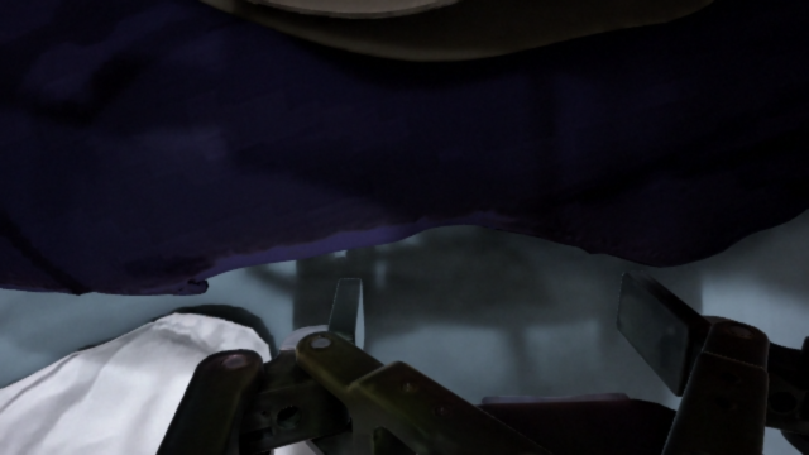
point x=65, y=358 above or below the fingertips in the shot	Below
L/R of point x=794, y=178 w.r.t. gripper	Right
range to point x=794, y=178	16.7 cm
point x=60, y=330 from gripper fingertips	17.4 cm
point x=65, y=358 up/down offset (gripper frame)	Down 3.2 cm
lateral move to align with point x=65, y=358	Left 15.9 cm
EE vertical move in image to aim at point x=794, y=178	Up
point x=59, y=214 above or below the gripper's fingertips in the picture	Above
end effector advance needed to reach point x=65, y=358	0.8 cm
